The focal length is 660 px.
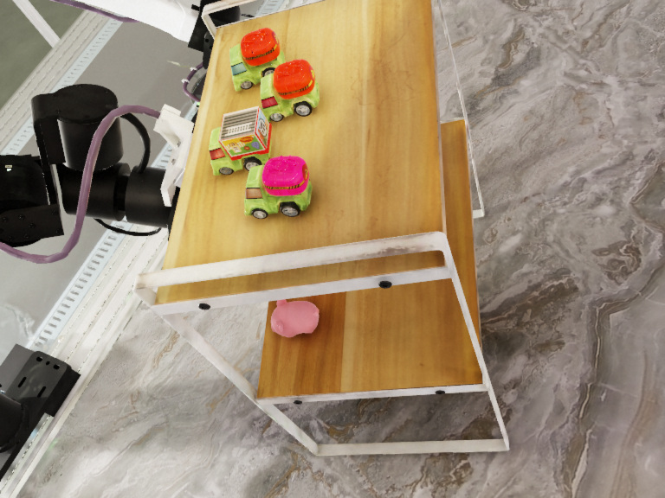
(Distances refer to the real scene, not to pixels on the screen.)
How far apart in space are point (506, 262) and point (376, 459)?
266 mm

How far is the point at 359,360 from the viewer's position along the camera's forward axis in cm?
56.6

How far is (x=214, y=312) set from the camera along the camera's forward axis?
33.66 inches

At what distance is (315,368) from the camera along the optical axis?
0.575m

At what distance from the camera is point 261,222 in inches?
17.82

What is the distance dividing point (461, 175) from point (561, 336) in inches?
8.08

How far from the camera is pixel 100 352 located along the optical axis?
2.899 feet

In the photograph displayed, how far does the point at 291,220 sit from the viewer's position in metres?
0.445

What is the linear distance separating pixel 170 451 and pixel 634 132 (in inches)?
26.41

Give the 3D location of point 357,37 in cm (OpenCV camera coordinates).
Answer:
(2.0, -17.1, 52.9)

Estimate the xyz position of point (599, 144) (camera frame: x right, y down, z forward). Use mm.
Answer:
(326, -127, 802)

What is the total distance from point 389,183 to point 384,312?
0.589 ft

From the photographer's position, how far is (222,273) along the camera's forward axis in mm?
406

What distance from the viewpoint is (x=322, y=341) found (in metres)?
0.588

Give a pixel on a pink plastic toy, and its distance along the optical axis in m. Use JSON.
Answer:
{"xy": [281, 322], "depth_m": 0.583}

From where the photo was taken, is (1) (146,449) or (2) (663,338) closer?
(2) (663,338)

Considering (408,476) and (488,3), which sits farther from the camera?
(488,3)

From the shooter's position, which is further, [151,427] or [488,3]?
[488,3]
